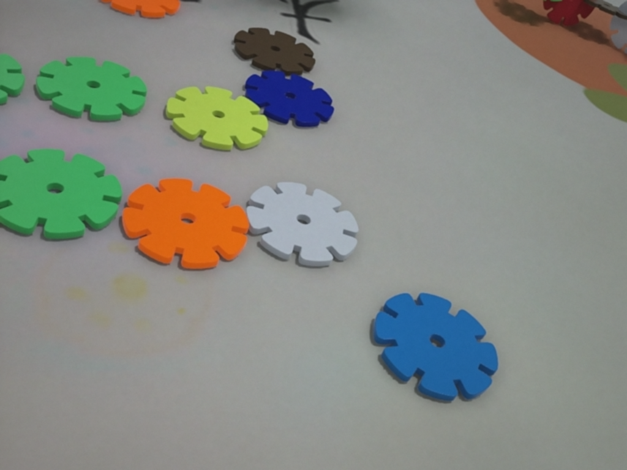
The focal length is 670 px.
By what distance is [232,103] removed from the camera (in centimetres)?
22.7

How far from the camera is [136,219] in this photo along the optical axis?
172 millimetres

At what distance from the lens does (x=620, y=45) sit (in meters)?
0.396

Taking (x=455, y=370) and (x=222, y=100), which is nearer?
(x=455, y=370)

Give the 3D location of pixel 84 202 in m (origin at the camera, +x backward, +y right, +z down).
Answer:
(-0.171, -0.059, -0.008)

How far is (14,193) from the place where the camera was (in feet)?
0.546

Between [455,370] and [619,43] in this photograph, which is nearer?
[455,370]

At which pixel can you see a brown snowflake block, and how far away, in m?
(281, 45), 0.269 m

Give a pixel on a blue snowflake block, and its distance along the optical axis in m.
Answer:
(466, 374), 0.165 m

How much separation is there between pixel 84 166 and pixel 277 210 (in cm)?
5.4

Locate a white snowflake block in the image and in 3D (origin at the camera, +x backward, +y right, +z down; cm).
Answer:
[280,235], at (-18.4, -0.9, 0.0)

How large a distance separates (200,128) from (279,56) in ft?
0.219

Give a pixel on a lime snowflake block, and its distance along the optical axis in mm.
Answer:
(185,112), 214 mm

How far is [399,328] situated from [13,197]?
101 millimetres

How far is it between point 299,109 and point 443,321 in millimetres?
98

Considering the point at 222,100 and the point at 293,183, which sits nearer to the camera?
the point at 293,183

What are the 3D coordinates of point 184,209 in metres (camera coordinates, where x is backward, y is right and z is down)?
(-0.180, -0.035, -0.007)

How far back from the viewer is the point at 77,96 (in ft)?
0.670

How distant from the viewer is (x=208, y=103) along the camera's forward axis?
0.222m

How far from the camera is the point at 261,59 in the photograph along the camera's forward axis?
25.5 centimetres

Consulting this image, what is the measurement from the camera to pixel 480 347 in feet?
0.570
